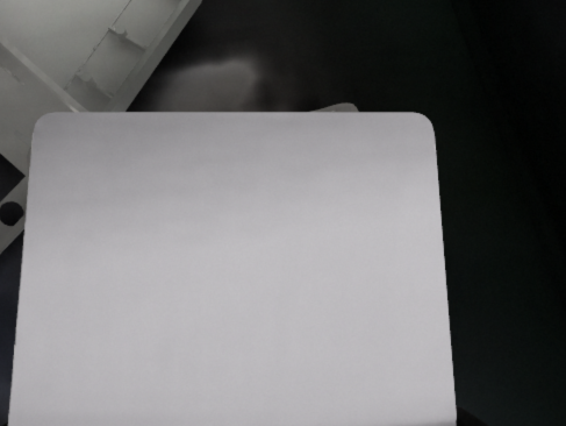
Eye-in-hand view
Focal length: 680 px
pixel (307, 399) z distance from camera (cm):
10.3
more distant: pixel (363, 135) or pixel (511, 218):
pixel (511, 218)
camera-to-pixel (528, 384) distance (cm):
19.1
Distance (pixel (363, 135), pixel (528, 384)) (cm):
11.2
distance camera to pixel (283, 121) (cm):
11.4
pixel (172, 283) distance from viewpoint (cm):
10.6
